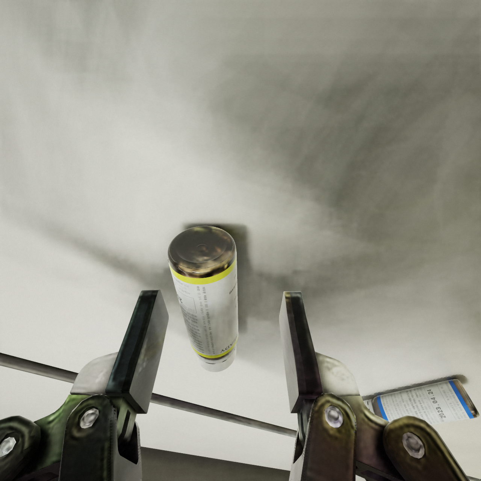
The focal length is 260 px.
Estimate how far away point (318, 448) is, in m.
0.06
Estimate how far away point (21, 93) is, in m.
0.07
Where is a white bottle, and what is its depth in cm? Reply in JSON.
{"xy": [216, 283], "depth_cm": 8.5}
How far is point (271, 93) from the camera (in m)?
0.07
